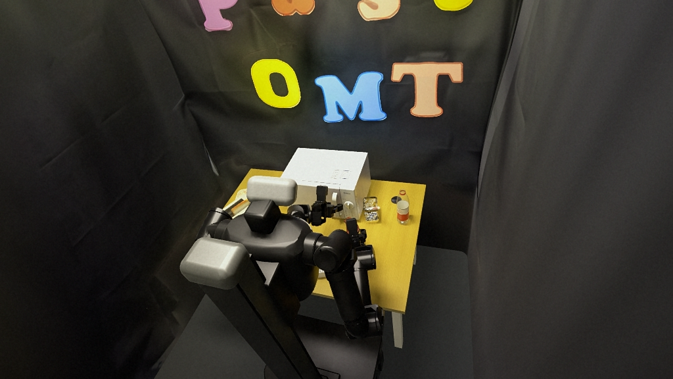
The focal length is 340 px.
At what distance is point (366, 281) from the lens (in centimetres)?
124.8

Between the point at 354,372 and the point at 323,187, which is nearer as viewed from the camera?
the point at 323,187

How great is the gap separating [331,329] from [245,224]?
1078 millimetres

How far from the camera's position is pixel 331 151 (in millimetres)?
1915

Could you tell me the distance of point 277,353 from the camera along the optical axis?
1.175 meters

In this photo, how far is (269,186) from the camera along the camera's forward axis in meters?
1.042

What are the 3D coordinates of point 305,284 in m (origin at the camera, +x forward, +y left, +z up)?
(1.131, 0.103, -0.320)

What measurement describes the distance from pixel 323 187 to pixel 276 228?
0.493 m

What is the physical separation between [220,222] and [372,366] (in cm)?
113.6

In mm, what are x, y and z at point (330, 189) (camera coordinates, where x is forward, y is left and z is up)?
(1711, 28, -2)

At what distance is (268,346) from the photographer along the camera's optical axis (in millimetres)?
1142

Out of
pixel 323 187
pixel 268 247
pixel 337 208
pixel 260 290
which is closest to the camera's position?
pixel 260 290

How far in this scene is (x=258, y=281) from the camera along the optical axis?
3.061 ft

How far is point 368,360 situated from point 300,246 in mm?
1059

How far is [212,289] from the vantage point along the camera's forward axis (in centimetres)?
90.7

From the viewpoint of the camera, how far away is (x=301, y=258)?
3.385 feet

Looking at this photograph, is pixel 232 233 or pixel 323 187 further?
pixel 323 187
